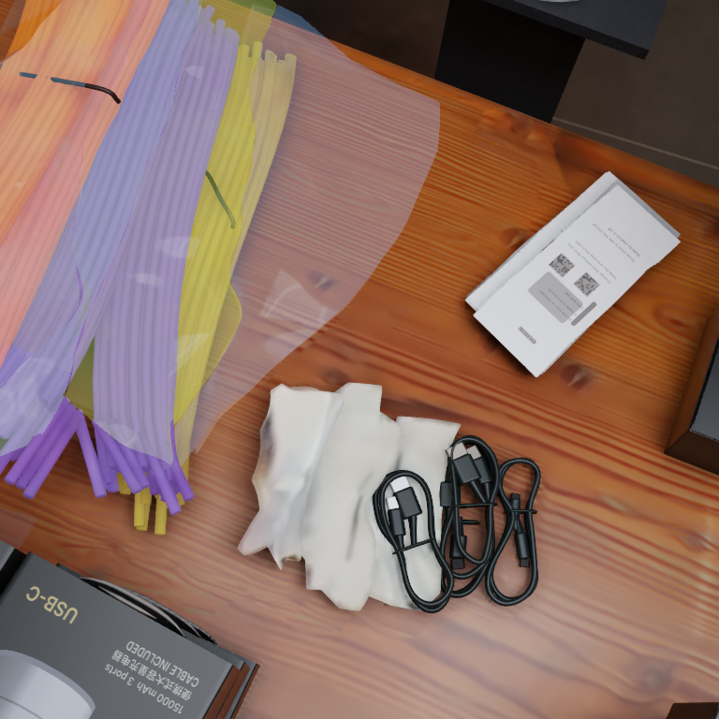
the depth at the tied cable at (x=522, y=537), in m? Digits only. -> 0.657
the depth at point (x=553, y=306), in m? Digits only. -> 0.686
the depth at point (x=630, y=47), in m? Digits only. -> 0.770
